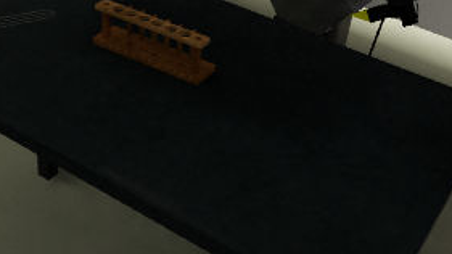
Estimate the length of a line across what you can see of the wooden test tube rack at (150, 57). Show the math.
Physical span ≈ 23.6 cm
Edges: (102, 19), (215, 65)
Span in pixels = √((215 - 102)² + (65 - 19)²) = 122 px
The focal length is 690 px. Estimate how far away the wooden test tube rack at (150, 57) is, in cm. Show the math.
Depth = focal length · physical span / span in pixels = 690 · 23.6 / 122 = 133.5 cm
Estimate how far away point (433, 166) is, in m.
1.146
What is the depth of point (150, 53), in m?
1.322
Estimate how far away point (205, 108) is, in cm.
121.4
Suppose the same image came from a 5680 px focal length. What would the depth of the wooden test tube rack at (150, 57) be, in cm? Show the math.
Depth = focal length · physical span / span in pixels = 5680 · 23.6 / 122 = 1098.8 cm
